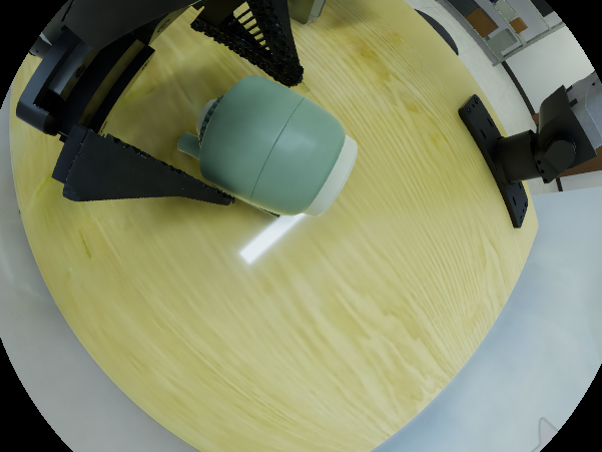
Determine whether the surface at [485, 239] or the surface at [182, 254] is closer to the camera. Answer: the surface at [182, 254]
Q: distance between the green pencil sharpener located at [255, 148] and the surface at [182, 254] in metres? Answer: 0.105 metres
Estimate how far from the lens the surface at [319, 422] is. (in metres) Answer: 0.163 metres
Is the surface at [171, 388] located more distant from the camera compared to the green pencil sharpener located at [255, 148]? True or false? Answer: true
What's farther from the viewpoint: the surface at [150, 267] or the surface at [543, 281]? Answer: the surface at [543, 281]
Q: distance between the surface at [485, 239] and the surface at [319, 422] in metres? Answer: 0.278 metres
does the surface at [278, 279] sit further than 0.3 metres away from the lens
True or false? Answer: false
